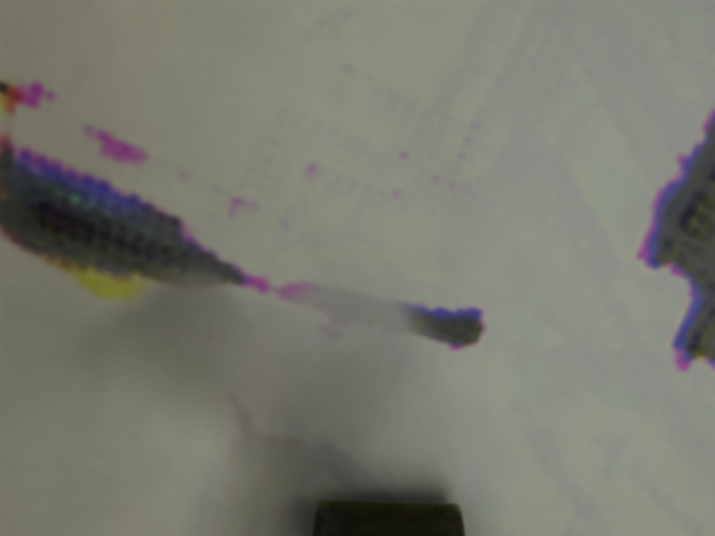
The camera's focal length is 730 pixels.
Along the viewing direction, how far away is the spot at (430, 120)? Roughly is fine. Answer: 12 cm
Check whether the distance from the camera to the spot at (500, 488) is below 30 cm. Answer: Yep
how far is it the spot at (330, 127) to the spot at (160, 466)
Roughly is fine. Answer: 7 cm
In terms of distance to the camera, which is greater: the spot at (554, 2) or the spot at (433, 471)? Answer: The spot at (433, 471)
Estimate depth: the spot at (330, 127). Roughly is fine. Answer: 12 cm
